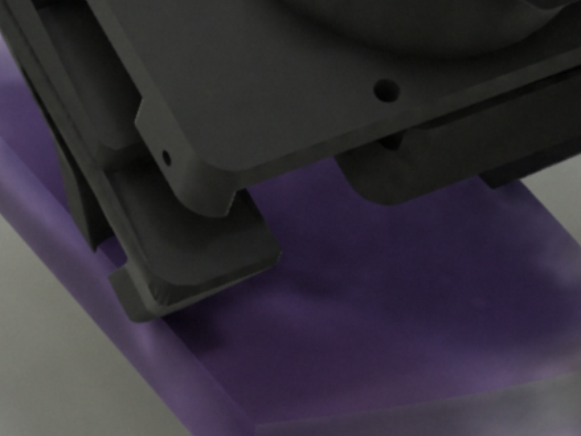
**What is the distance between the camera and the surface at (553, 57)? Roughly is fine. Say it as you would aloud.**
Forty-seven centimetres.

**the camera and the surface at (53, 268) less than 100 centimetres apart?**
Yes.

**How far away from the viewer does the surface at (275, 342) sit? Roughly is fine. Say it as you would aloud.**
Fifty-two centimetres.

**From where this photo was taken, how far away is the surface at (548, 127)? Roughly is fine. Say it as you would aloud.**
Fifty centimetres.

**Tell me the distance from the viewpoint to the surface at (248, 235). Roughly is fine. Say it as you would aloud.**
Forty-eight centimetres.

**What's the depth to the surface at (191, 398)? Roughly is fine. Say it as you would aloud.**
Fifty-three centimetres.

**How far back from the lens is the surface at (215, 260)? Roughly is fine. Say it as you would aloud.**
Forty-eight centimetres.

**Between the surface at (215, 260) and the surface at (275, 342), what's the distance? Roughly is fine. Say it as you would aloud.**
Five centimetres.

